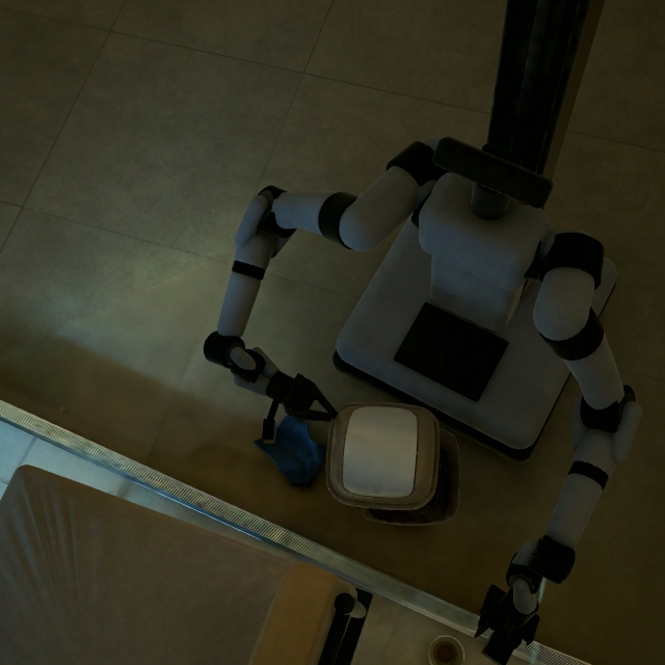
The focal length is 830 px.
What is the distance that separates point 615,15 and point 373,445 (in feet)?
4.808

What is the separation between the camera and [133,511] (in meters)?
1.374

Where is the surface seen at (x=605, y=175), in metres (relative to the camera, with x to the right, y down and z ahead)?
(0.684, -0.395, 2.077)

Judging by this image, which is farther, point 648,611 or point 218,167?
point 218,167

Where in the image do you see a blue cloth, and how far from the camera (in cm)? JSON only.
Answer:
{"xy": [303, 455], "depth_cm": 187.2}

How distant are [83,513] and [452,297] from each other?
2.589ft

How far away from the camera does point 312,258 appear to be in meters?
2.074

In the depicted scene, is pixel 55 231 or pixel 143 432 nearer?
pixel 143 432

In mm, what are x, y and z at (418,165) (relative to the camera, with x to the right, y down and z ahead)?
(142, -277, 1374)

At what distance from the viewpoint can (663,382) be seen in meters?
1.882

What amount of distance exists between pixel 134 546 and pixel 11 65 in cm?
162.8

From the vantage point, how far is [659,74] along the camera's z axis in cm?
216.3

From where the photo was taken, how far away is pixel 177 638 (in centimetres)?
129.0

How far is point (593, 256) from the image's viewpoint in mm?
1293

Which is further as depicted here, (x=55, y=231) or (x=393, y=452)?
(x=55, y=231)

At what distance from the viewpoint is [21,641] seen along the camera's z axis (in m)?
1.304

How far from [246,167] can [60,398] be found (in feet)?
2.481

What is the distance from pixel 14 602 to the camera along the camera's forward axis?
4.357 feet
